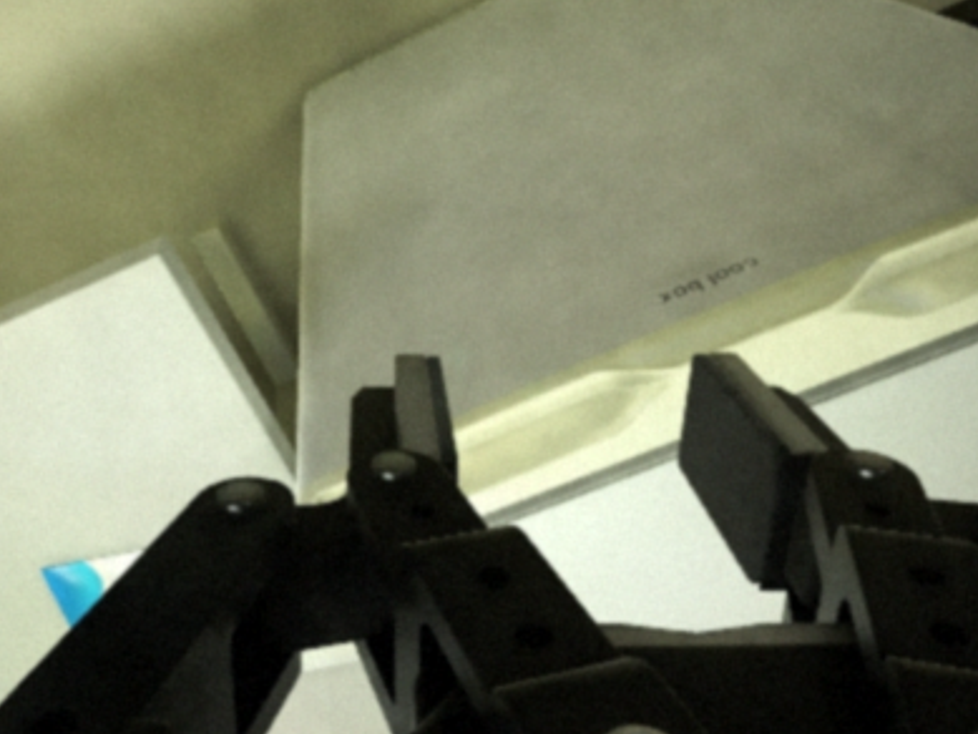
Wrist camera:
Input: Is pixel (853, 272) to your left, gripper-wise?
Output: No
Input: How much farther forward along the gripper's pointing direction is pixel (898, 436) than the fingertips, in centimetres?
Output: 27.2 centimetres
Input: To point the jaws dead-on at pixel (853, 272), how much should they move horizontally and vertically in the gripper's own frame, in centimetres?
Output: 18.6 centimetres to the right / 6.1 centimetres down
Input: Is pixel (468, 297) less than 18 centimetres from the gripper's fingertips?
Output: No
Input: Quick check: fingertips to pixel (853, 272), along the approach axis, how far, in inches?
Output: 10.9 inches
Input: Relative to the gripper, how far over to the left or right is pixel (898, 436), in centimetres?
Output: 22.0 centimetres to the right
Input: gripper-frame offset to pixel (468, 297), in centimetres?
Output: 2.6 centimetres to the right / 11.6 centimetres down / 40.6 centimetres forward
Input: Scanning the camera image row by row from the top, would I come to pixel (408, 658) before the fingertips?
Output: No
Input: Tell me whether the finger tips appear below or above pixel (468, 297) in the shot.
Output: Below
